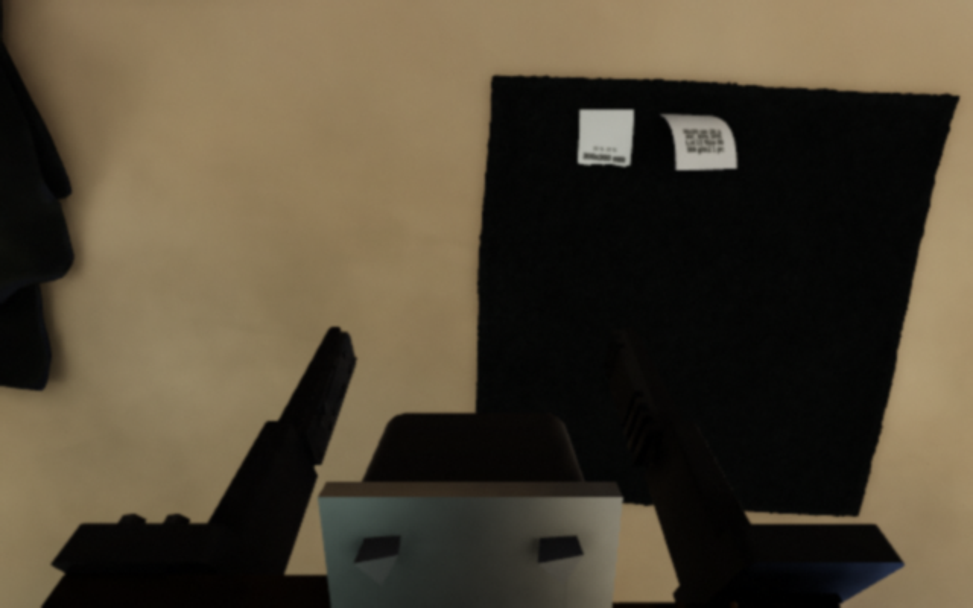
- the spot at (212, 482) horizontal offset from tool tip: Left: 22 cm
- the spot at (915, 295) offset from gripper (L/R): Right: 31 cm
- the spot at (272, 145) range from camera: 28 cm
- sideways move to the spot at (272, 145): Left: 15 cm
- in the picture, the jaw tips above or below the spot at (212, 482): Above
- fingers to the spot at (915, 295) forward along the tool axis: 14 cm
